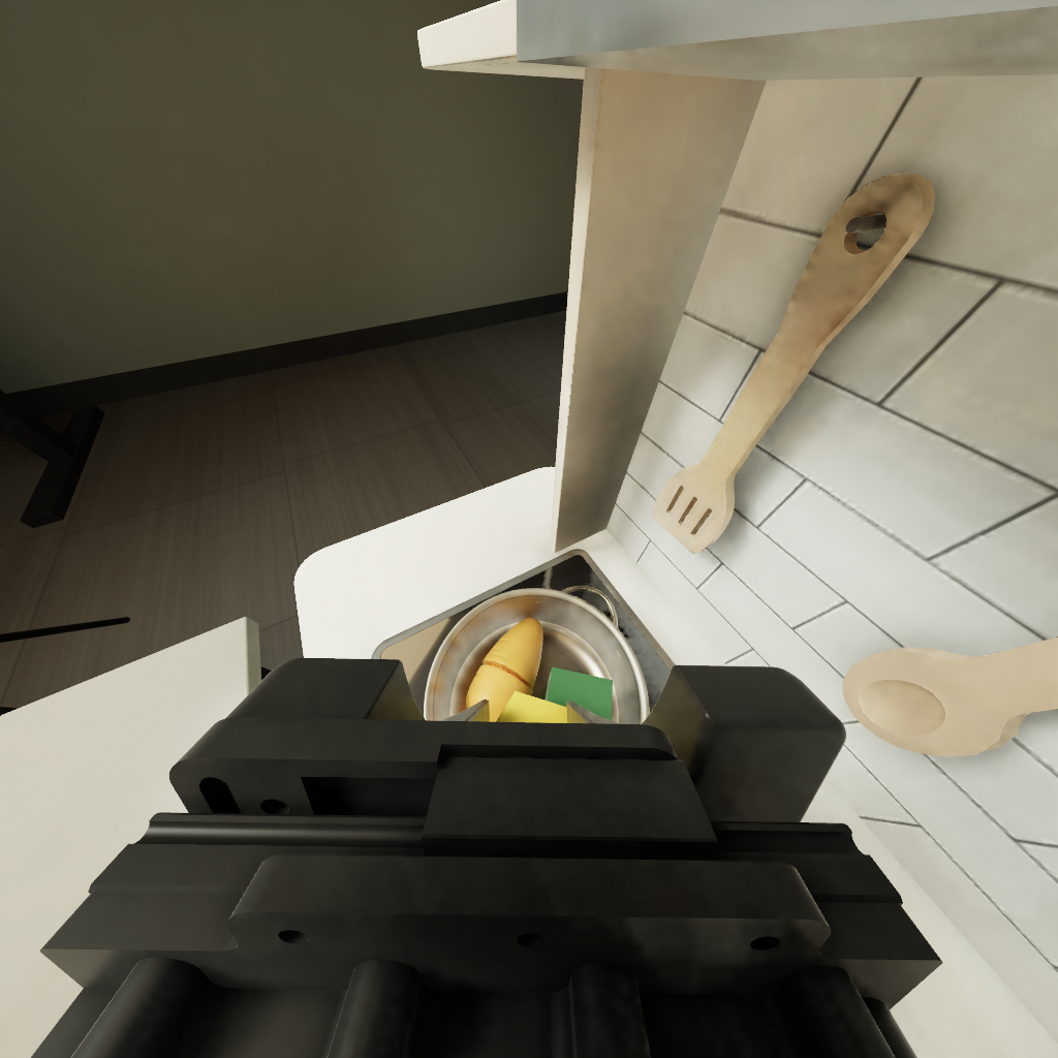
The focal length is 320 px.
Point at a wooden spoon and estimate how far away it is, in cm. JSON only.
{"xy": [956, 705], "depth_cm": 11.1}
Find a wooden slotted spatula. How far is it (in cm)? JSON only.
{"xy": [814, 297], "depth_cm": 10.3}
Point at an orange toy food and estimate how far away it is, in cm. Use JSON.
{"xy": [523, 661], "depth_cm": 20.1}
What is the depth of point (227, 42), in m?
0.975
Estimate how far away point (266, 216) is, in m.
1.242
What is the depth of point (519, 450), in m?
1.238
